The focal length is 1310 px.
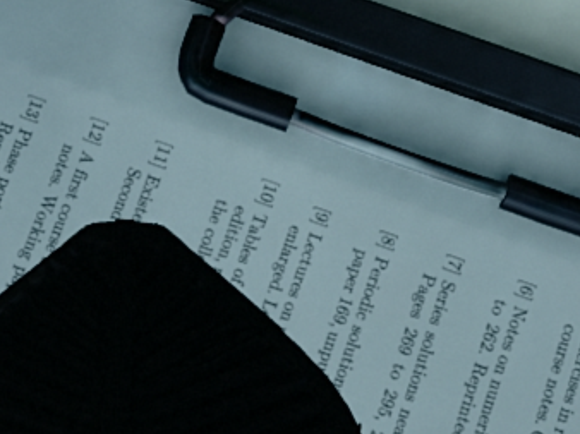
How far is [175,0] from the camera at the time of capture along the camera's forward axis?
0.911 feet

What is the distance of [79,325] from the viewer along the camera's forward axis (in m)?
0.140

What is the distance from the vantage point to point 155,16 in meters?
0.276

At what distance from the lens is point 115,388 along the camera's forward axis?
133 mm

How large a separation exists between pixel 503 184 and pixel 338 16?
0.161ft

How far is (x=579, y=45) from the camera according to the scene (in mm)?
292

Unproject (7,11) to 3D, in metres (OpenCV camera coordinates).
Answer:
(-0.060, -0.044, 0.272)

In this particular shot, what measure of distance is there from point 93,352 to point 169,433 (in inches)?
0.58

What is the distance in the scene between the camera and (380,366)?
0.269 m

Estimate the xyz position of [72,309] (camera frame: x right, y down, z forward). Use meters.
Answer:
(-0.024, 0.010, 0.144)

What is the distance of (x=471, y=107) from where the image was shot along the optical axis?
28.1 centimetres

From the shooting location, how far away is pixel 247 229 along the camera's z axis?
0.270 metres

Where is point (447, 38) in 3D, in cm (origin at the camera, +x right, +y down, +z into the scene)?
(3.3, -3.8, 27.9)

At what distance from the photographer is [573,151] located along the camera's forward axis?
11.10 inches
